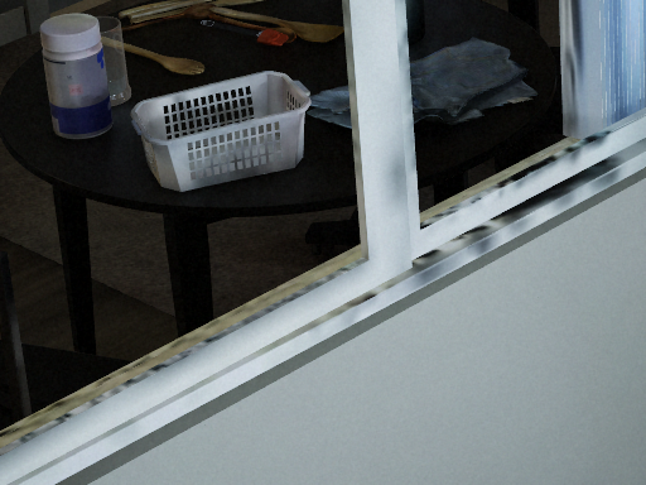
Input: Say the depth of the white lidded plastic jar at (61, 52). (Unit: metres)
Output: 4.44 m
Input: Can you tell me which is farther away, the spot at pixel (476, 81) or the spot at pixel (213, 469)?
Output: the spot at pixel (476, 81)
Input: depth of the blue grey cloth at (472, 73)
(Unit: metres)
Output: 4.61 m
Input: Checking: how far is the white plastic basket at (208, 152) from my camera right now? (Unit: metres)
Output: 4.42 m
Input: How far into the scene is the wooden utensil at (334, 30), counting from the camera? (Unit: metres)
Output: 4.86 m
Input: Given the spot at pixel (145, 365) and the spot at pixel (186, 62), return the one farther from the camera.
Output: the spot at pixel (186, 62)
Input: Please identify which of the spot at pixel (419, 401) and the spot at pixel (481, 5) is nearest the camera.
Output: the spot at pixel (419, 401)
Input: Between the red-headed spatula at (274, 38) and the blue grey cloth at (472, 73), how far is it? (Unit: metres)
Output: 0.44 m
